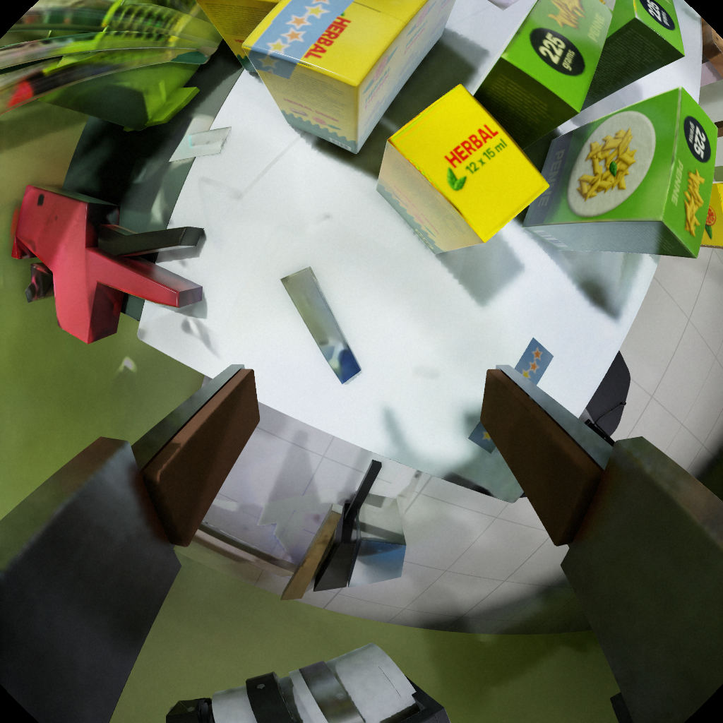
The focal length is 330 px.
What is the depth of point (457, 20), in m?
0.177
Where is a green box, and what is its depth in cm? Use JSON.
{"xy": [666, 174], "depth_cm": 9.1}
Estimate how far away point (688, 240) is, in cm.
9.7
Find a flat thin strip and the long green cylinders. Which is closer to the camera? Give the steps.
Flat thin strip: at (318, 323), depth ≈ 25.5 cm
Long green cylinders: at (141, 59), depth ≈ 12.7 cm
Compare the depths: 12.7 < 25.5
Closer: long green cylinders
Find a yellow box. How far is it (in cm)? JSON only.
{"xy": [472, 172], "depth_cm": 12.5}
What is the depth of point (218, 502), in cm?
124.8
